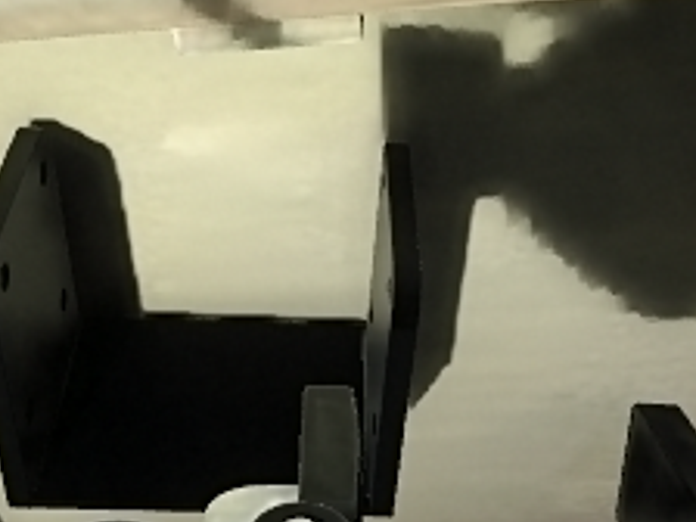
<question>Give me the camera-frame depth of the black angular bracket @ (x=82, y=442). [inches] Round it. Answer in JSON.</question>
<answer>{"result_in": 10}</answer>
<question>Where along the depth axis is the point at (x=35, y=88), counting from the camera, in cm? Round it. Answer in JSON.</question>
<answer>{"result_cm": 25}</answer>
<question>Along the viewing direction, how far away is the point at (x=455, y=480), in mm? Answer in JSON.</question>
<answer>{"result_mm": 363}</answer>
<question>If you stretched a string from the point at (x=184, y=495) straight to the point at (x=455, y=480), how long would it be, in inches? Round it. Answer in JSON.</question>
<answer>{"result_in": 5}</answer>
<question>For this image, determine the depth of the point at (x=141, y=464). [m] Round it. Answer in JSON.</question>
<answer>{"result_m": 0.26}</answer>
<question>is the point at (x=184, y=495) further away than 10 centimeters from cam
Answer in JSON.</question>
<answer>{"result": true}</answer>
